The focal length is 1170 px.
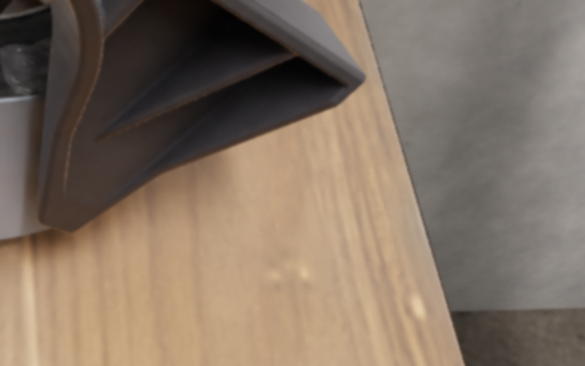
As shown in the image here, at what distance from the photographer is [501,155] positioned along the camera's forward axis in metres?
1.190

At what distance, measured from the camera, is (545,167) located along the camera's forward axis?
4.001ft

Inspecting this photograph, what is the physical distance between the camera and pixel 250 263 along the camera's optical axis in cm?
30.5

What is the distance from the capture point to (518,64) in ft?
3.571

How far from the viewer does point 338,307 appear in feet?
0.993

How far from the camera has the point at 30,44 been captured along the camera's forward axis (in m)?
0.260

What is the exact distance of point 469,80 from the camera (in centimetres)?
109.3

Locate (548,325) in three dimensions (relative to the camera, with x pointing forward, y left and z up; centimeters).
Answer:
(143.3, -31.0, -17.4)

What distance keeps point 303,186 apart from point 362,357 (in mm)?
55

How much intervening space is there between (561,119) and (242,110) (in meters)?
0.951

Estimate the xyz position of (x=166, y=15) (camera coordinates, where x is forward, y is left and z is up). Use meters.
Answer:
(0.223, 0.024, 0.032)

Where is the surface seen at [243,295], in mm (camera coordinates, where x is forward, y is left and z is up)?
(298, 13, -29)

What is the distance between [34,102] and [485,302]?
1.205 meters

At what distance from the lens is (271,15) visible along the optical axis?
8.28 inches

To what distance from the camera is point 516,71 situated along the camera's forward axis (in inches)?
43.10
